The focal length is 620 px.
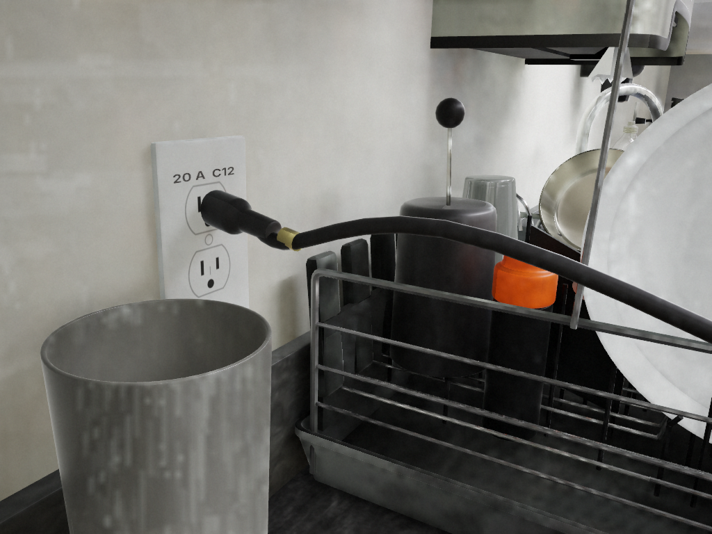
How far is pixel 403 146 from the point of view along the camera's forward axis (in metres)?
0.564

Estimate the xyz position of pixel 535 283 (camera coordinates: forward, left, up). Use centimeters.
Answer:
(39.5, -11.5, -1.0)

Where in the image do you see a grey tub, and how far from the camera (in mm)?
(133, 419), 205 mm

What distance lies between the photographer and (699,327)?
9.23 inches

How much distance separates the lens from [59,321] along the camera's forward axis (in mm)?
285

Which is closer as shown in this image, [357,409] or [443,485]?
[443,485]

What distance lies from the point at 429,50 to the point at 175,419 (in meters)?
0.467

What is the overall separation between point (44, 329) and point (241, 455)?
11.7 centimetres

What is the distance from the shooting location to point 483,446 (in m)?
0.488

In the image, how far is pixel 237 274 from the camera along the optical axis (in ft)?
1.253

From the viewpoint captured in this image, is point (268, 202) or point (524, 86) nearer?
point (268, 202)

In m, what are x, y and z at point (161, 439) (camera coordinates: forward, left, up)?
(0.209, 0.066, -0.058)

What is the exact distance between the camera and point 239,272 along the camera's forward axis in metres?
0.384

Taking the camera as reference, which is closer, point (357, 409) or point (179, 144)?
point (179, 144)

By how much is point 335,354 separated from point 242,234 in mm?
120

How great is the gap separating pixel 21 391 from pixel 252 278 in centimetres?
15.9

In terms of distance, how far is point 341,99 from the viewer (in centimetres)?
46.1

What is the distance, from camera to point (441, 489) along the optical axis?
392 mm
